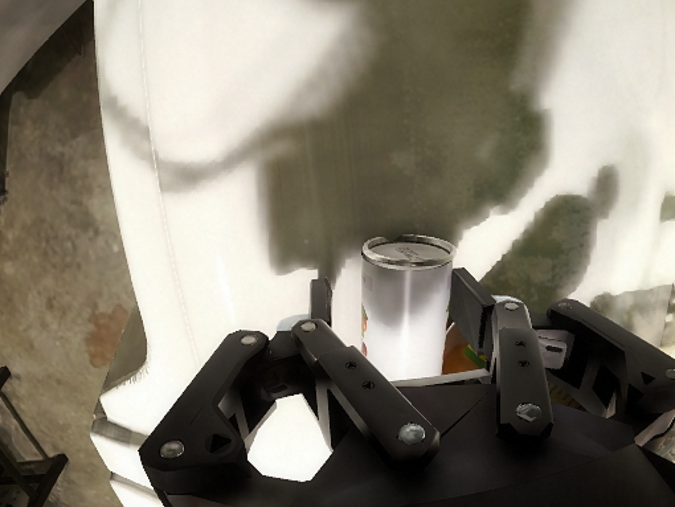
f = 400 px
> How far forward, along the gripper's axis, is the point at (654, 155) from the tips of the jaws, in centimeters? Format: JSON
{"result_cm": 8.2}
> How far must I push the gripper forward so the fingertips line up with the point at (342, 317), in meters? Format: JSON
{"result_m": 0.014}
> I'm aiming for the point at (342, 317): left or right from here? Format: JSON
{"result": "left"}
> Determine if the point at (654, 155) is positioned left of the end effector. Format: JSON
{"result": false}
